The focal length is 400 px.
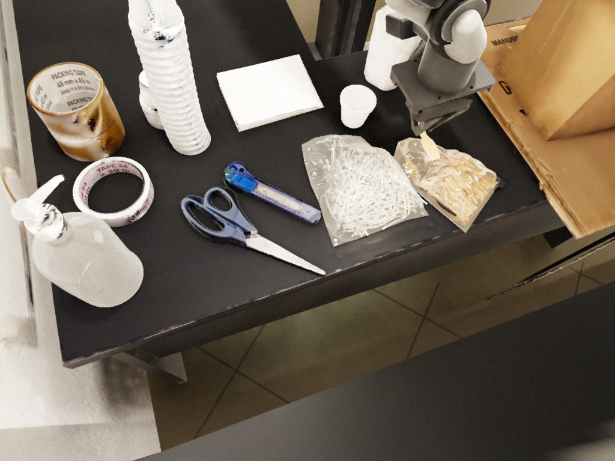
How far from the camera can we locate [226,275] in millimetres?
491

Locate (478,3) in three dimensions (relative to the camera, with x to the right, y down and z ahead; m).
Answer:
(0.143, -0.190, 0.333)

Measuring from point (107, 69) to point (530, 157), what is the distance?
65.5 centimetres

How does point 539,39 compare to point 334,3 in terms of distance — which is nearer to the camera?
point 539,39

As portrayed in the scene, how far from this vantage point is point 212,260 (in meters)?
0.498

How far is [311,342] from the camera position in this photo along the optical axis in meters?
1.058

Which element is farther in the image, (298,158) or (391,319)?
(391,319)

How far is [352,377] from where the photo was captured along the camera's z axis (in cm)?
102.9

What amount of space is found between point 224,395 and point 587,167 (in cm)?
88.7

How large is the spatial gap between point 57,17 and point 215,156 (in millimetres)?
377

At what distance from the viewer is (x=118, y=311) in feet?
1.513

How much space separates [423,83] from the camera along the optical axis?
443 millimetres

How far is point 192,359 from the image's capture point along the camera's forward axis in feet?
3.322

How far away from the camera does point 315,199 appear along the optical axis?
548mm

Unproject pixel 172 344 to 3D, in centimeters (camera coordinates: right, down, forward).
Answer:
(-23.4, 19.8, 69.0)

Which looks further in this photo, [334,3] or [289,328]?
[289,328]

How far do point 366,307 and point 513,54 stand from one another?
0.708 meters
